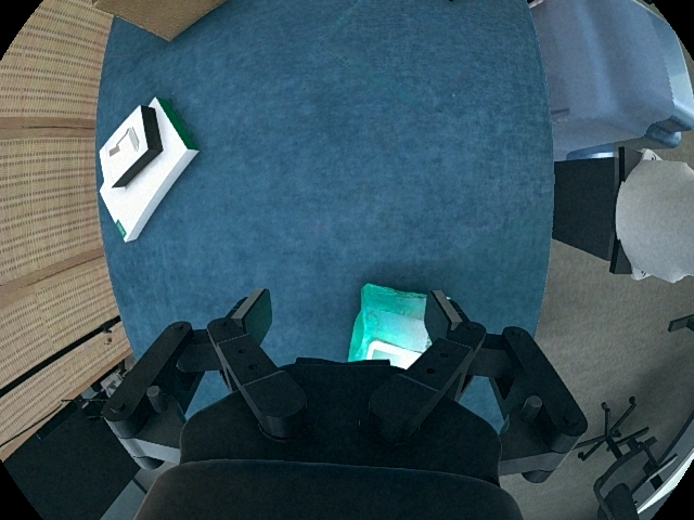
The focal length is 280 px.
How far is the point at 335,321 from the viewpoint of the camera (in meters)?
0.329

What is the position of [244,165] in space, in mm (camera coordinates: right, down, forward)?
(-120, -111, 295)

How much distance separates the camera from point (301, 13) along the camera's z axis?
0.771 ft

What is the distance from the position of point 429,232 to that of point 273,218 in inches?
6.90

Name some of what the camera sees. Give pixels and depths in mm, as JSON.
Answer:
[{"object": "thin black pole", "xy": [71, 347], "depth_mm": 474}]

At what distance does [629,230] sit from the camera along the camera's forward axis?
21.2 centimetres

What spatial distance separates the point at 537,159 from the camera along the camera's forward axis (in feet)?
0.799

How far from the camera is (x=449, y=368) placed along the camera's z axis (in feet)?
0.230

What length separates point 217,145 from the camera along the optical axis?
29.4cm

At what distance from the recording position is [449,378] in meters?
0.066

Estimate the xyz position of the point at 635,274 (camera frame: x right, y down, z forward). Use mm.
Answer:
(407, 21, 234)

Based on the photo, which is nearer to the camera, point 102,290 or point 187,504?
point 187,504

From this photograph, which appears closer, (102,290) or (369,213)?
(369,213)

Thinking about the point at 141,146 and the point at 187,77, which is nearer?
the point at 141,146

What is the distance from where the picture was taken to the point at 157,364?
0.239 feet

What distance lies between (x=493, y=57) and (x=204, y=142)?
1.188 ft

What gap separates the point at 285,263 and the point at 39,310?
39.29 inches

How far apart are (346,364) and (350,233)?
0.223 meters
